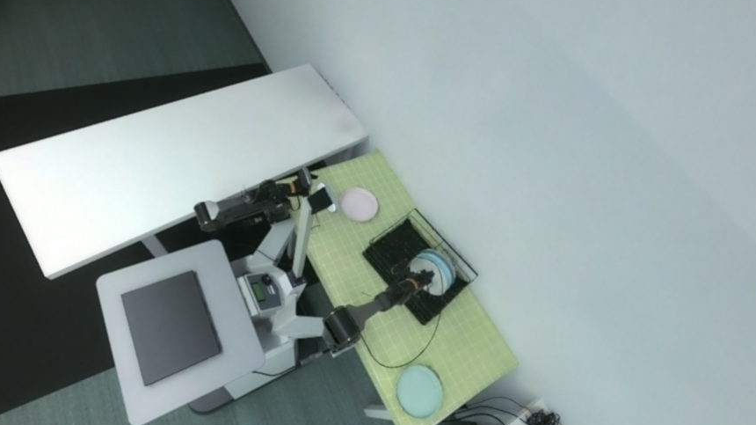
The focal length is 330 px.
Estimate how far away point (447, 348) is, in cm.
136.3
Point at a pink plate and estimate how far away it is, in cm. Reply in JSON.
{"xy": [363, 201], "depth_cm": 159.0}
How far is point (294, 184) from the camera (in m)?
1.303
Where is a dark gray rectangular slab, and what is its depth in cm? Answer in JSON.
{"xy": [182, 324], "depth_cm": 111.4}
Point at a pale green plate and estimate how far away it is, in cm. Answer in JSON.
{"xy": [411, 382], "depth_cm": 126.1}
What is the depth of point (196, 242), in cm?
208.4
